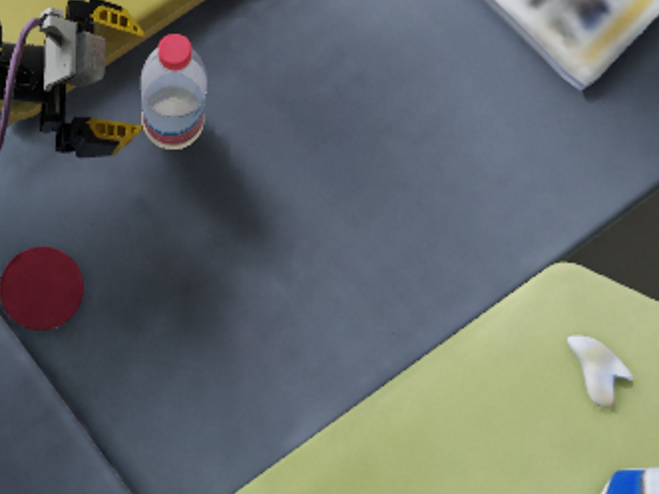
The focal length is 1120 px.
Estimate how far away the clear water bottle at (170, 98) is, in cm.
110.2
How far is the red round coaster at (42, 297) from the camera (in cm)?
120.1
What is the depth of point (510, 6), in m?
1.264
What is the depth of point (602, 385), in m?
1.166
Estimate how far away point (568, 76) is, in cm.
125.2
